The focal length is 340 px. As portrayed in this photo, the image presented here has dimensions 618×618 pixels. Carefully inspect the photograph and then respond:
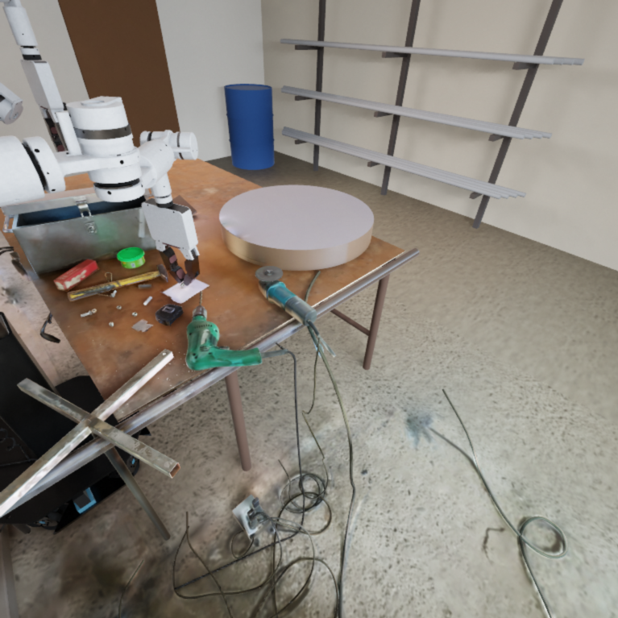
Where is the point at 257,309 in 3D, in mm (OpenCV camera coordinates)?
(-173, 2, 1152)

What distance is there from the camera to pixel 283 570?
3.926ft

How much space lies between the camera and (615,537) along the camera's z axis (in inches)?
52.07

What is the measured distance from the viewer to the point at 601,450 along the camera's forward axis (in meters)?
1.60

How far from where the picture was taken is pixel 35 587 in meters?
1.13

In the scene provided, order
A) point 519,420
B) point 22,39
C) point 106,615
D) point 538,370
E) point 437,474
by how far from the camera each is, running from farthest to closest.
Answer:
point 538,370
point 519,420
point 437,474
point 106,615
point 22,39

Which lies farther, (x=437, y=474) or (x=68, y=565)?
(x=437, y=474)

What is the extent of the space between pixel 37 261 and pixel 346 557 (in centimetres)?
154.7

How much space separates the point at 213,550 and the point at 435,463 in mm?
962

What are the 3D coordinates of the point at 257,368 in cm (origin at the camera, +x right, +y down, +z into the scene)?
(-28.3, 32.6, 188.4)

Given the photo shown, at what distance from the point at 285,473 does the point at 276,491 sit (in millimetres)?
79

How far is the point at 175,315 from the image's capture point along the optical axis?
1.09 m

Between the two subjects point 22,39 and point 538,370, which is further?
point 538,370

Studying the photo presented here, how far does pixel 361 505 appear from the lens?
1.37m

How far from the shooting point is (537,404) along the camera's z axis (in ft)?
5.83

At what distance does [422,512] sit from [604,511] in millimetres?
752

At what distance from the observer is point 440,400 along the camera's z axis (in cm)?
177.4
